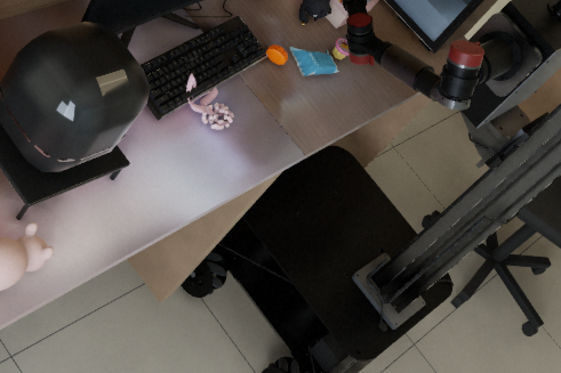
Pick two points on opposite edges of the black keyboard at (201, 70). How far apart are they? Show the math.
Real size ≈ 13.3 cm
Opposite edges: (185, 42), (212, 88)
Apparent size = √((212 − 185)² + (88 − 42)²) = 53 px
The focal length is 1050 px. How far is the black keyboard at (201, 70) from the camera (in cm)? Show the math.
Depth = focal length × real size ÷ apparent size = 1050 × 13.3 ÷ 53 = 263.5 cm
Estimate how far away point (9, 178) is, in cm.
196.1
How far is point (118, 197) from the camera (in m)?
2.148
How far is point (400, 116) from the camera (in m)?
3.526
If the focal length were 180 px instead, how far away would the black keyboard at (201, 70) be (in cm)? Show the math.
Depth = focal length × real size ÷ apparent size = 180 × 13.3 ÷ 53 = 45.2 cm
